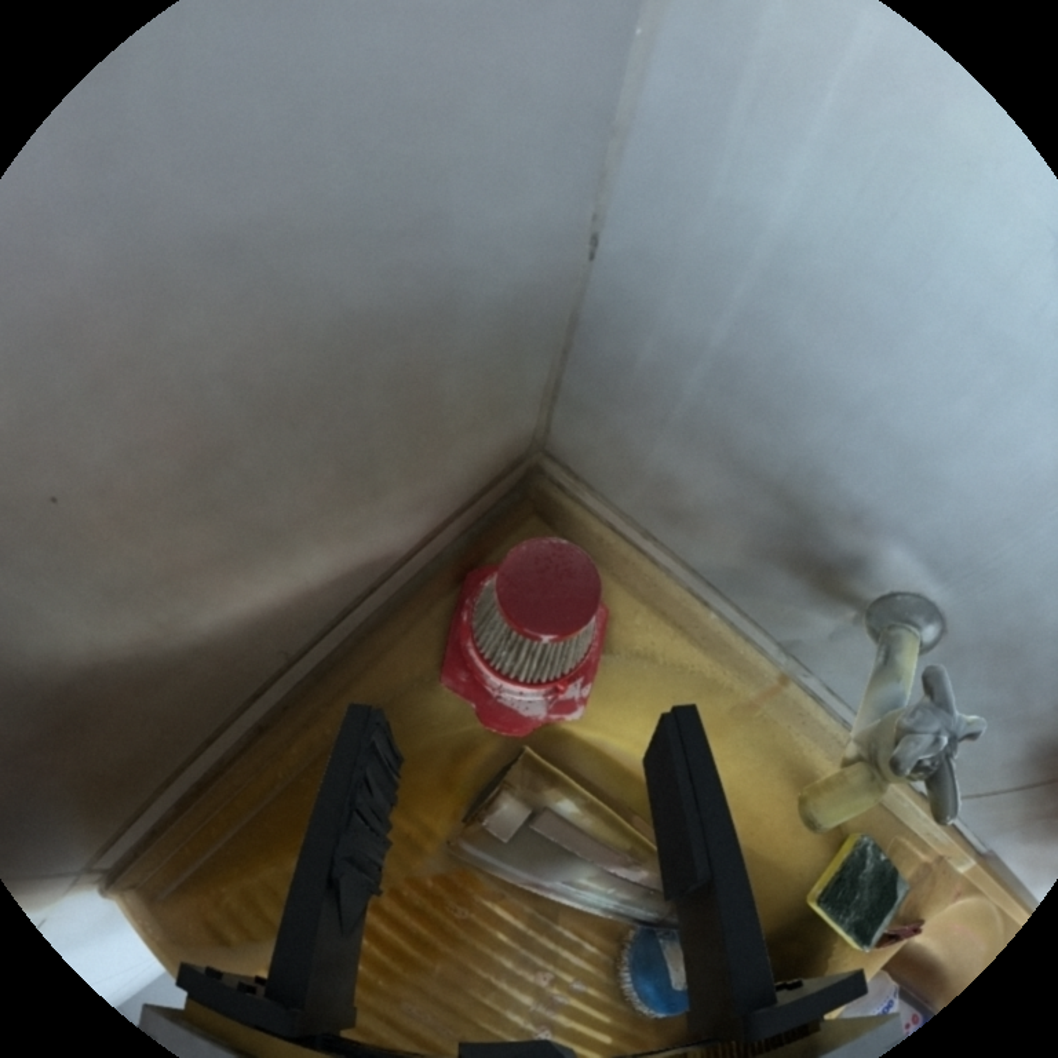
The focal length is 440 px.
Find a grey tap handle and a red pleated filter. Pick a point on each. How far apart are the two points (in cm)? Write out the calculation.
Grey tap handle: pixel (931, 755), depth ≈ 8.9 cm
Red pleated filter: pixel (554, 624), depth ≈ 17.9 cm
Offset across the image ≈ 13.3 cm
Depth offset = 17.9 − 8.9 = 9.0 cm
Straight-line distance = √(offset across the image² + depth offset²) = √(13.3² + 9.0²) = 16.1 cm
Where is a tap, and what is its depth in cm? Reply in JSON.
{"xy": [893, 666], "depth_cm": 14.5}
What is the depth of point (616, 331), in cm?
19.2
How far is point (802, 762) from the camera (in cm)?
25.4
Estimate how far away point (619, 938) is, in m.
0.28
